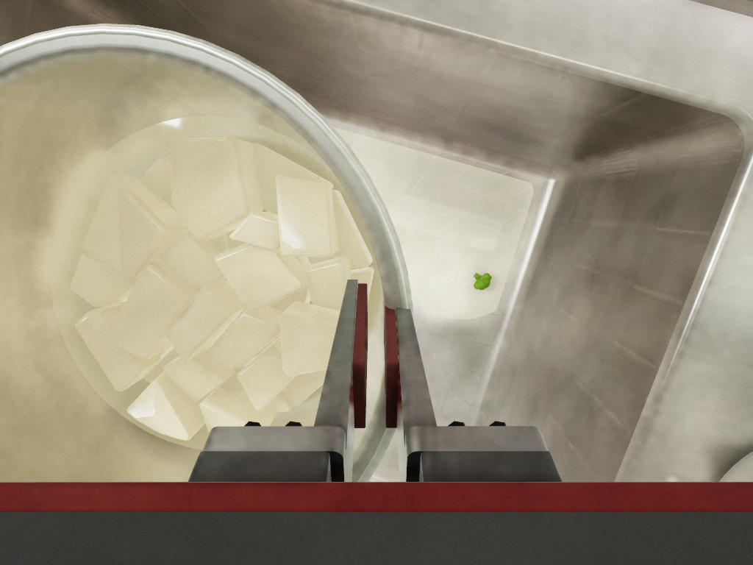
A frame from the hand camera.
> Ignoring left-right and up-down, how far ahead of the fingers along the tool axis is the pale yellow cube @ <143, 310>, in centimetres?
4.1 centimetres
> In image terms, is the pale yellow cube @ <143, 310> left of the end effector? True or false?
true
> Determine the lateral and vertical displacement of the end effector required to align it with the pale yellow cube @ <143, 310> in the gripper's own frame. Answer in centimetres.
left by 10.2 centimetres and down by 2.5 centimetres
